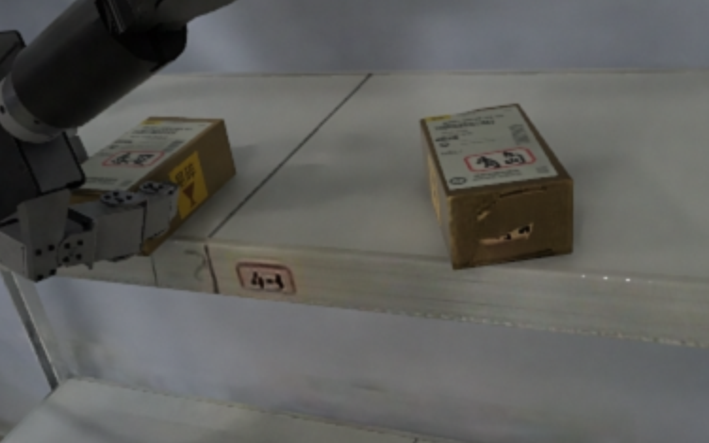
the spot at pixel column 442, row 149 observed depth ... 54.1 centimeters.
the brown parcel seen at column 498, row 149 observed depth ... 52.8 centimeters.
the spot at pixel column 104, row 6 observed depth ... 34.5 centimeters.
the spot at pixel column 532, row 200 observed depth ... 48.0 centimeters.
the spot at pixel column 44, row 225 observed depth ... 43.1 centimeters.
